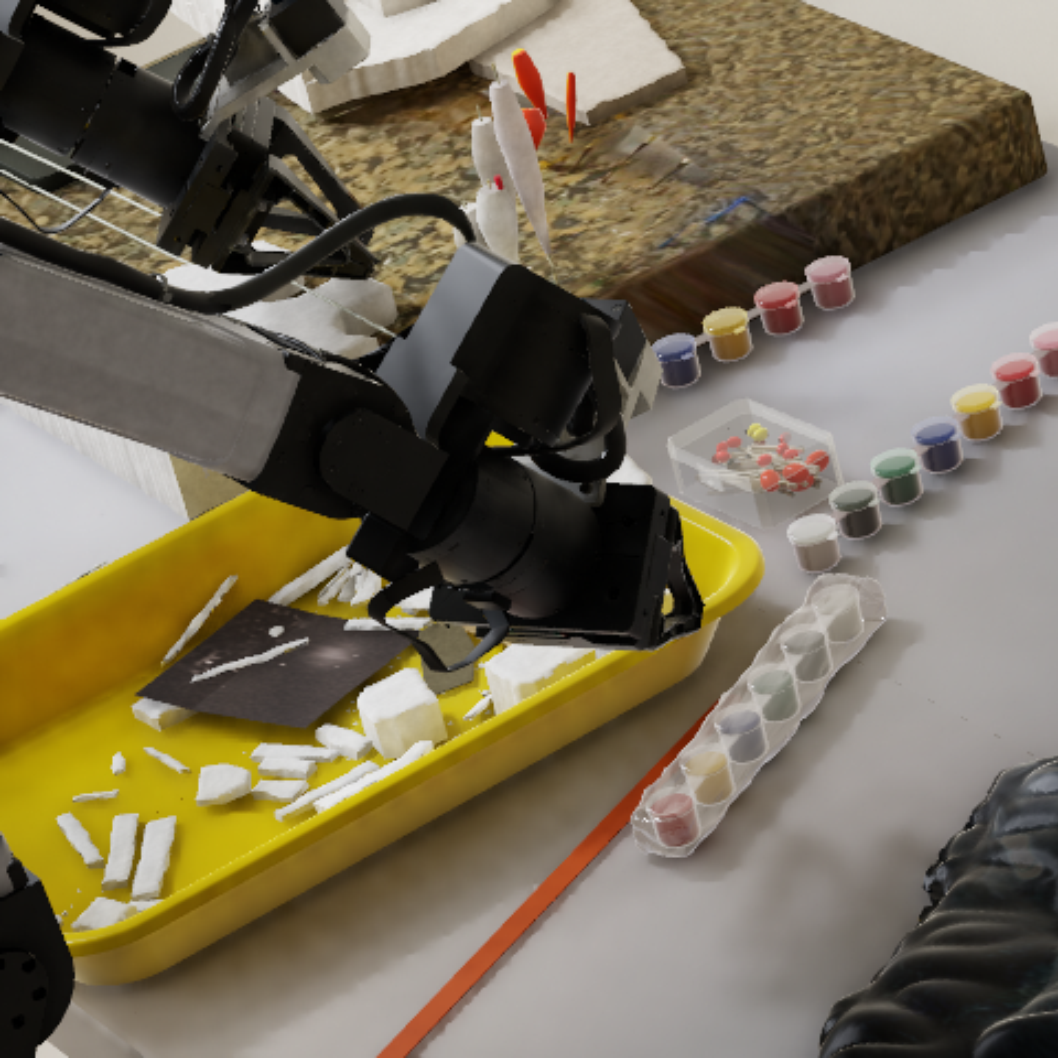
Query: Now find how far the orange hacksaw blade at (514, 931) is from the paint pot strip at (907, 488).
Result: They're about 1.2 feet apart.
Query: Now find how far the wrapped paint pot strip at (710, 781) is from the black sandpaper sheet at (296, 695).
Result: They're about 0.9 feet apart.
